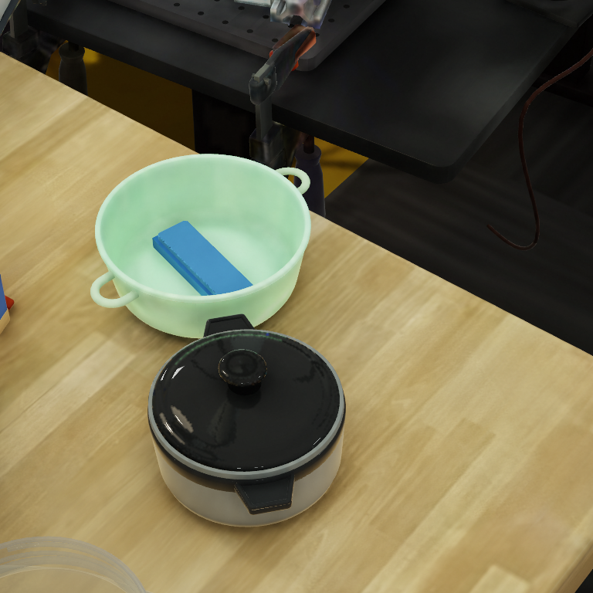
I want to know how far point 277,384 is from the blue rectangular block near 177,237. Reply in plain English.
Straight-line distance, point 277,384 to the blue rectangular block near 177,237: 0.22 m.
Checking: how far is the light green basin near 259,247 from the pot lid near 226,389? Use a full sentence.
The distance from the light green basin near 259,247 to the pot lid near 226,389 is 0.22 m.
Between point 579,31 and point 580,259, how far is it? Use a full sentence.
A string stretched from point 580,259 to point 579,31 would measure 0.37 m.
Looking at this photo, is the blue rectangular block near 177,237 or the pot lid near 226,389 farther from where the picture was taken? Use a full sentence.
Measured from the camera, the farther of the blue rectangular block near 177,237 and the pot lid near 226,389 is the blue rectangular block.
